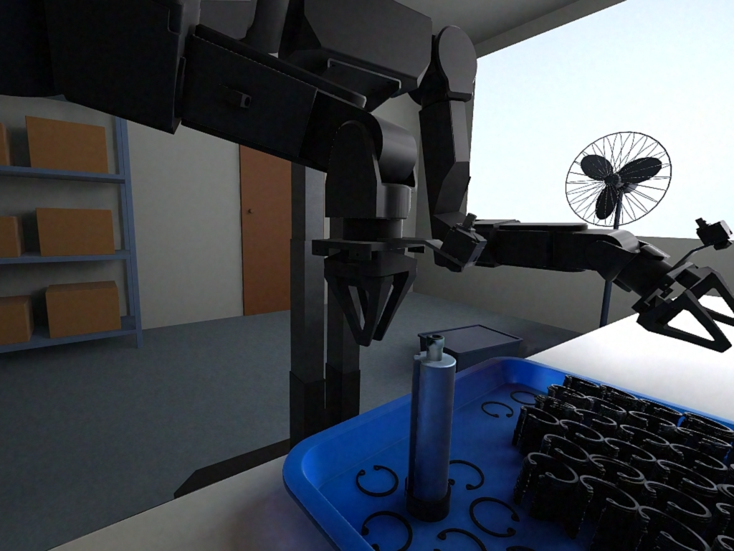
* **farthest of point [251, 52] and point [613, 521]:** point [251, 52]
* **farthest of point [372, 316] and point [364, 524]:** point [372, 316]
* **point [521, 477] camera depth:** 28.5 centimetres
